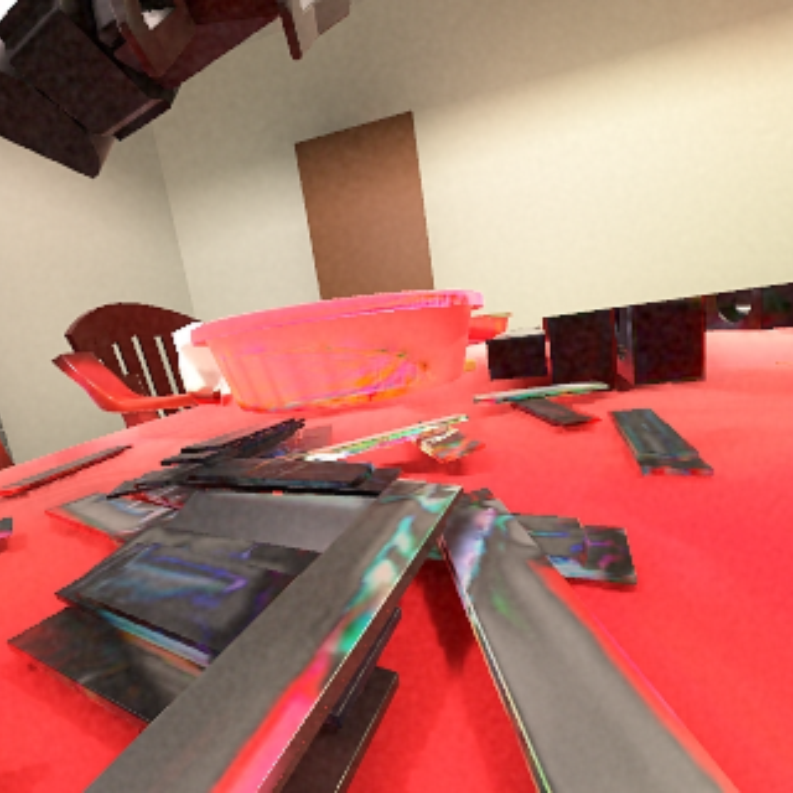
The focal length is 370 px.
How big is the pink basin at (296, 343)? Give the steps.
Actual span: about 13.1 cm
Edge pixels: (218, 368), (467, 337)
Apparent span = sqrt((467 - 218)^2 + (368 - 337)^2) = 251 px
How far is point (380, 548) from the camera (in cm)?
3.7
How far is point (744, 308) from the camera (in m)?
0.274
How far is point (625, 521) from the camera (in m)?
0.052
